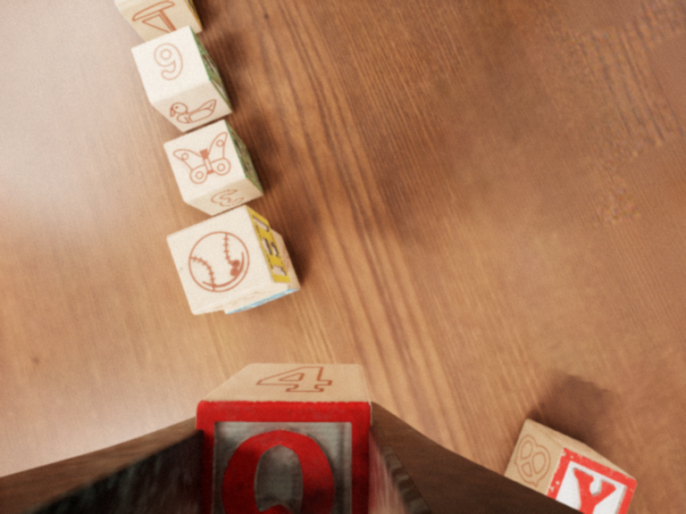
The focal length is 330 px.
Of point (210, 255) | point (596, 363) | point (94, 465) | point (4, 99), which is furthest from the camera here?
point (4, 99)

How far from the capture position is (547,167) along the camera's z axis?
17.3cm

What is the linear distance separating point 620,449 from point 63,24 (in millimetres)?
369

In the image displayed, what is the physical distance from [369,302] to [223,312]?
0.247 ft

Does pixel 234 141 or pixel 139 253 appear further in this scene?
pixel 139 253

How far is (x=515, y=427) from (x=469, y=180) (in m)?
0.124

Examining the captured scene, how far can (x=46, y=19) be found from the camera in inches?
7.53

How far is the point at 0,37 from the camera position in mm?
191

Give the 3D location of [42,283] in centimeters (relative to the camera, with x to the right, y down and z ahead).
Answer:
(-16.0, 1.4, 17.8)

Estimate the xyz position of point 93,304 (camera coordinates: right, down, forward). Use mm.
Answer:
(-131, 25, 176)

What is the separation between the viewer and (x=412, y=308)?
0.555 feet

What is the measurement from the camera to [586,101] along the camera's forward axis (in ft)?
0.573

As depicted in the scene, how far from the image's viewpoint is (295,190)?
0.580 feet

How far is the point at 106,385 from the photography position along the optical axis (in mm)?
172

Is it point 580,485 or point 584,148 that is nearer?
point 580,485

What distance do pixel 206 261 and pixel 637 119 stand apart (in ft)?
0.720

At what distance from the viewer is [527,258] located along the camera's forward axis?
0.169 m

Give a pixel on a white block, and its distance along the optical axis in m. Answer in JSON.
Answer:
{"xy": [213, 252], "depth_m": 0.114}
